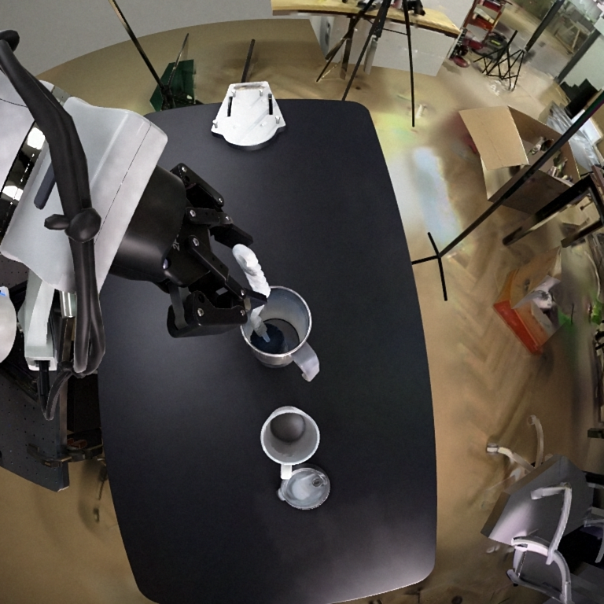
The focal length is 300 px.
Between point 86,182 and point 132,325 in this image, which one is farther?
point 132,325

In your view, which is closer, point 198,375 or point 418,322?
point 198,375

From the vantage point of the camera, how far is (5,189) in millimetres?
70

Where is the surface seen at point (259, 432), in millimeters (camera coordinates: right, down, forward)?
(-78, 242, 525)

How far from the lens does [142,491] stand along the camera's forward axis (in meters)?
0.468

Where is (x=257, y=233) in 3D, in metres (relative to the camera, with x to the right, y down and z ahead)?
(-0.093, -0.143, 0.621)

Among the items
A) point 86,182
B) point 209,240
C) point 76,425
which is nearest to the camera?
point 86,182

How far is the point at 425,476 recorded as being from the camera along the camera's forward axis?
52.5cm

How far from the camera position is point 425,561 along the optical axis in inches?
18.49

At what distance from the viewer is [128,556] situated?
16.48 inches

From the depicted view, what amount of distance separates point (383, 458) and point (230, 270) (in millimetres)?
483

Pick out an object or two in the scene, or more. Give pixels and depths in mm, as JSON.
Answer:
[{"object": "white mug", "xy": [286, 444], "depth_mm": 494}, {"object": "grey round lid", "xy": [305, 495], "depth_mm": 492}, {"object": "silver metal plate", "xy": [251, 126], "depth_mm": 674}]

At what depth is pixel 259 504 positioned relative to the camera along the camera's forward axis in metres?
0.488

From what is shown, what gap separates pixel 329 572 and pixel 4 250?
72.1 centimetres

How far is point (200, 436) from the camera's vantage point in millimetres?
512

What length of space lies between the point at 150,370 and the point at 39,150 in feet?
1.746

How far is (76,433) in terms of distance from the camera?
1049 millimetres

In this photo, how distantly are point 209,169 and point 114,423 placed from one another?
603mm
